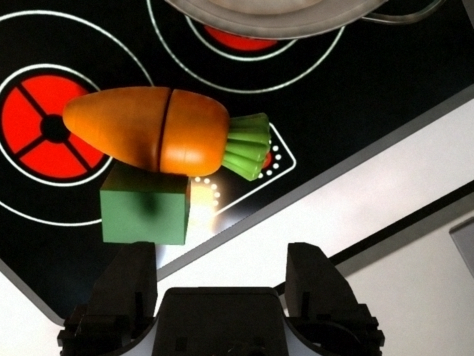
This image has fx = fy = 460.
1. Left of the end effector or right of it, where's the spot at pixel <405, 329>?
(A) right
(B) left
A
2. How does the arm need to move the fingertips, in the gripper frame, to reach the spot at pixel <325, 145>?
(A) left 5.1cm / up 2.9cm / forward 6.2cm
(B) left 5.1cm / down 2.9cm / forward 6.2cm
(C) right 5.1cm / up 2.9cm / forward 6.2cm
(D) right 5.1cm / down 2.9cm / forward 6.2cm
C
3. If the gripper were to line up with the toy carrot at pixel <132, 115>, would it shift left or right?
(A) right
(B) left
B
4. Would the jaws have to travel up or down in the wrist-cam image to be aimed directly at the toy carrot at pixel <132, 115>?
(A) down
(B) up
B
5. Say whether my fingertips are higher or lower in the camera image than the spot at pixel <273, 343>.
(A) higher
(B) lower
A
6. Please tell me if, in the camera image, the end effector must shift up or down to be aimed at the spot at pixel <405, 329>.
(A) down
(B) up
A
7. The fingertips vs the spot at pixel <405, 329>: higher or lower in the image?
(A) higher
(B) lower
A
